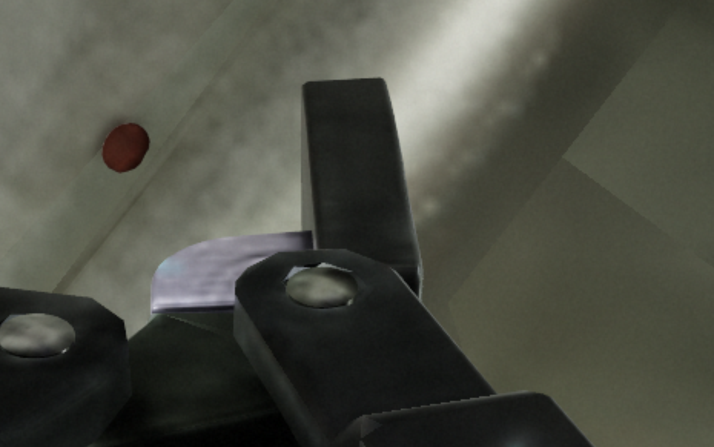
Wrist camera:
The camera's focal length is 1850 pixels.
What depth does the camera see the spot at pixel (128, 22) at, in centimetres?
33.1
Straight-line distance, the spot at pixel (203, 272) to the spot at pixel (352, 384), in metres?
0.027
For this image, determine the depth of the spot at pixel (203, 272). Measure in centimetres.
13.3
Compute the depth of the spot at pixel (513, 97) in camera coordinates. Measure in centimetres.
33.1
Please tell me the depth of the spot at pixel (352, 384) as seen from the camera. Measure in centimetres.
10.9
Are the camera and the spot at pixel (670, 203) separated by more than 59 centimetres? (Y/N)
N
